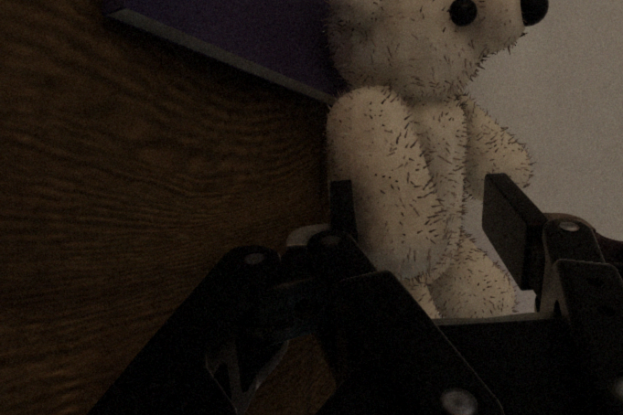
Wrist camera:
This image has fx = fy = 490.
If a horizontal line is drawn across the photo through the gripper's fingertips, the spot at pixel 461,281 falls below it.
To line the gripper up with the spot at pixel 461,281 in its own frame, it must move 2 inches down.
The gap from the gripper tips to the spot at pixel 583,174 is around 9 inches.
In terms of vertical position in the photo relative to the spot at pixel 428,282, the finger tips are further up.
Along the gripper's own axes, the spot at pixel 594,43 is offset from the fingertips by 6 inches right, 1 inch up and 8 inches forward.
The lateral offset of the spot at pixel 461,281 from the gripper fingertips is 1 inch right.
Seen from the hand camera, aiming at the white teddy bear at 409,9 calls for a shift up.
